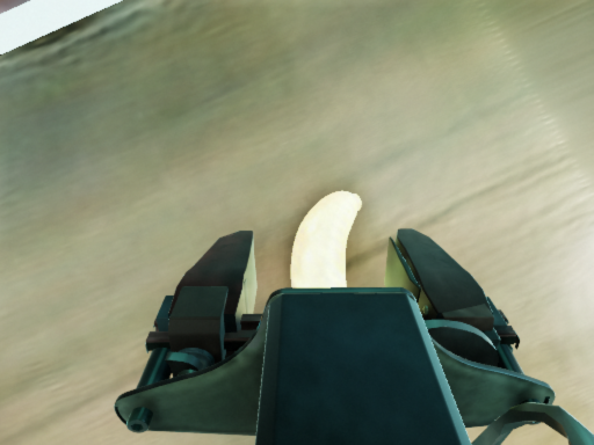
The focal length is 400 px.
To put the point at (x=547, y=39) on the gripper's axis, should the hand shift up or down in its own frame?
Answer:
It's up.
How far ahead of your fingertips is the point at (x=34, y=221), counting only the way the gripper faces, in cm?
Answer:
It's 3.7 centimetres.
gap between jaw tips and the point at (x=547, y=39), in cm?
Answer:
The gap is 15.1 centimetres.
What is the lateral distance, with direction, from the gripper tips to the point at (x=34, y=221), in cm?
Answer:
13.1 centimetres left, approximately.
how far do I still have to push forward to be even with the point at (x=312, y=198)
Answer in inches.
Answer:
1.7 inches ahead.
